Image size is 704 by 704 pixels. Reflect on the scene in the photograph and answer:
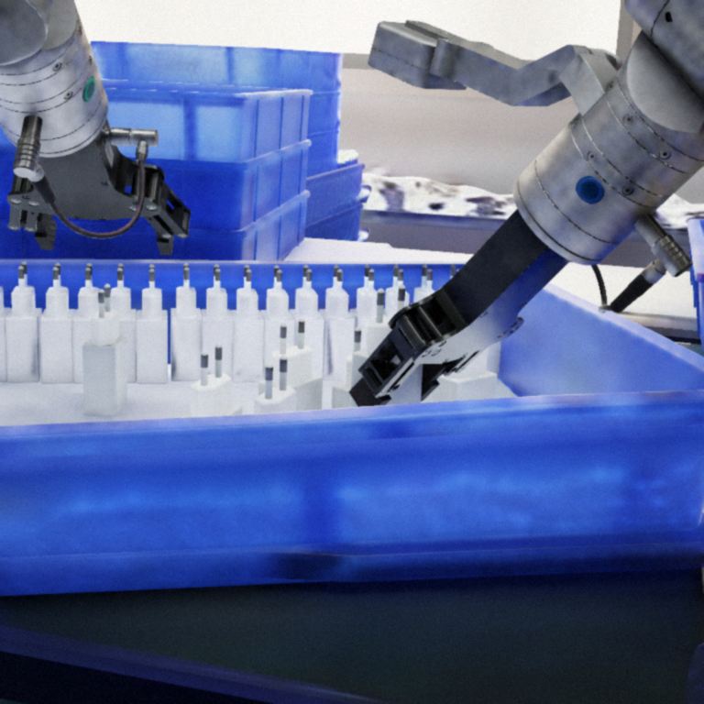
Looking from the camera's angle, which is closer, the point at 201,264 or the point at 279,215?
the point at 201,264

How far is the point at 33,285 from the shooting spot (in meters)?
0.859

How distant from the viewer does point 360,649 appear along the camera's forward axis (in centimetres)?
48.1

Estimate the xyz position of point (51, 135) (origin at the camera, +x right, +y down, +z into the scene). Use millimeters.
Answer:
(-151, -109, 569)

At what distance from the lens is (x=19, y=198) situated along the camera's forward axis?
665mm

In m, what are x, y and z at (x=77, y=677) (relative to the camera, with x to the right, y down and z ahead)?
(-0.112, 0.133, 0.463)

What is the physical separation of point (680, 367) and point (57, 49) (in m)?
0.349

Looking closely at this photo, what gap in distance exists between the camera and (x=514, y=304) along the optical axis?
58.2 centimetres

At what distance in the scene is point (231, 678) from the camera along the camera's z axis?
452 mm

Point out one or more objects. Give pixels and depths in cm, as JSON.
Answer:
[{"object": "white plug", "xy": [181, 365], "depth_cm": 84.8}]

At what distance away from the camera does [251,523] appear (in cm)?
52.5

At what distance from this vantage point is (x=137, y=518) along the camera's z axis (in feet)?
1.686

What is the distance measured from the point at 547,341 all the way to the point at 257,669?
1.302 feet

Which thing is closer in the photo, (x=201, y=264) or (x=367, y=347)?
(x=367, y=347)

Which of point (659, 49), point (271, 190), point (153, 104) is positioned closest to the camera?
point (659, 49)

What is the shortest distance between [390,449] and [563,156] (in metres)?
0.155

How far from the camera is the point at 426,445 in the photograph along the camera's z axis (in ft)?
1.730

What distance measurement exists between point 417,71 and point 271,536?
24.2 cm
